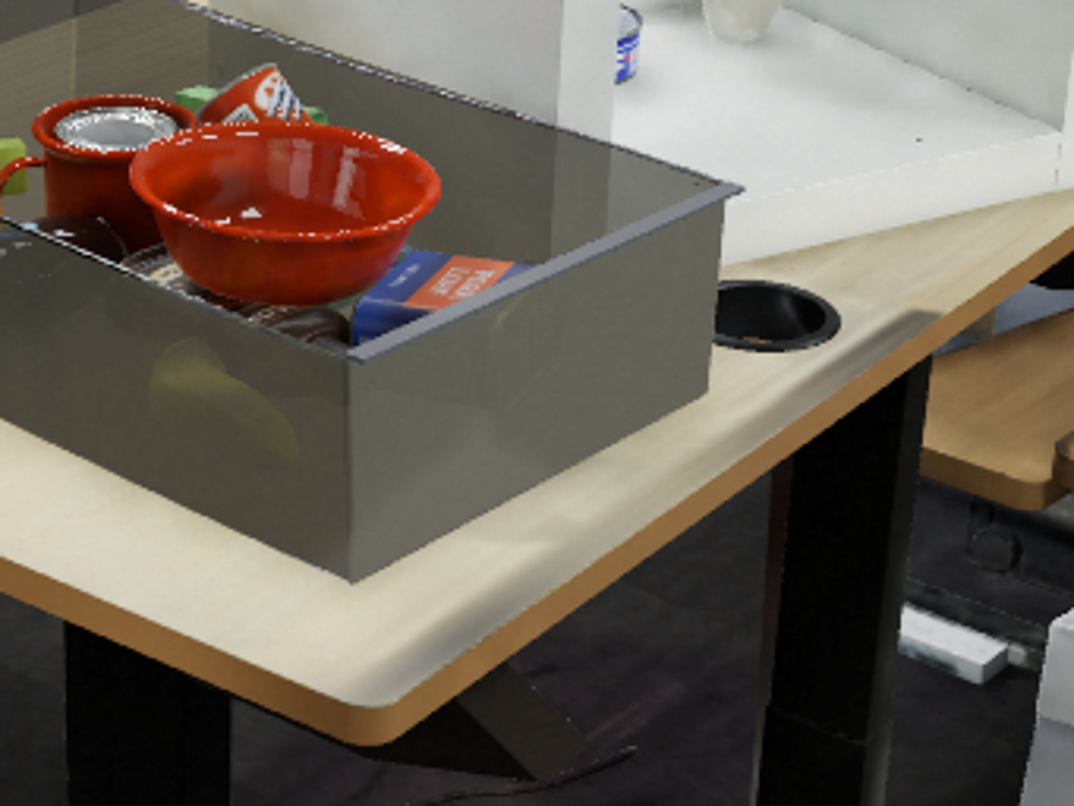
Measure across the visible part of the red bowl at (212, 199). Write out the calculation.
Actual span ≈ 13.6 cm
Edges: (154, 212), (428, 212)
Span in the image = 428 - 154 = 274 px
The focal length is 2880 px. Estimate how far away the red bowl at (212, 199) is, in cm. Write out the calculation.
Depth = focal length * actual span / span in the image = 2880 * 13.6 / 274 = 142.9 cm
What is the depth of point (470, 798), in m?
2.952
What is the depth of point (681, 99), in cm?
175.9
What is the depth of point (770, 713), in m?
2.098
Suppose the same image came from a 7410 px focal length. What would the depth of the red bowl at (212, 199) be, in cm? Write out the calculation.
Depth = focal length * actual span / span in the image = 7410 * 13.6 / 274 = 367.8 cm
